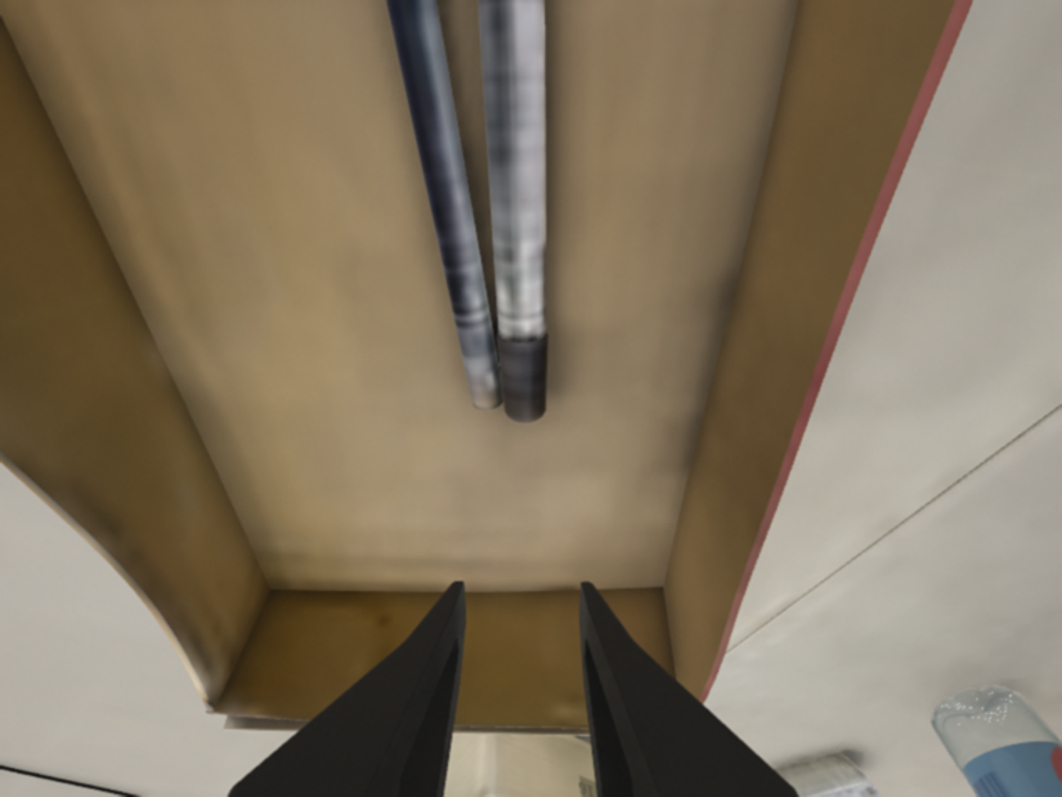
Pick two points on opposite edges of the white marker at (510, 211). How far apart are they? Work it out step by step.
Real size ≈ 1.7 cm
Edges: (491, 211), (546, 211)
Apparent size = 546 − 491 = 55 px
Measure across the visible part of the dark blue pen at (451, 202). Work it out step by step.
Real size ≈ 1.3 cm
Edges: (430, 207), (470, 198)
Apparent size = √((470 − 430)² + (207 − 198)²) = 41 px
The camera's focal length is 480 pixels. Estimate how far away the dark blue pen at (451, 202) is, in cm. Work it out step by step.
Distance from the camera = focal length × real size / apparent size = 480 × 1.3 / 41 = 15.2 cm
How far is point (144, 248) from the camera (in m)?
0.168
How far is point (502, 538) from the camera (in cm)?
25.0
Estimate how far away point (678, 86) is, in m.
0.144
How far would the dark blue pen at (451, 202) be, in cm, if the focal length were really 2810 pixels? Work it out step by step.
Distance from the camera = focal length × real size / apparent size = 2810 × 1.3 / 41 = 89.1 cm
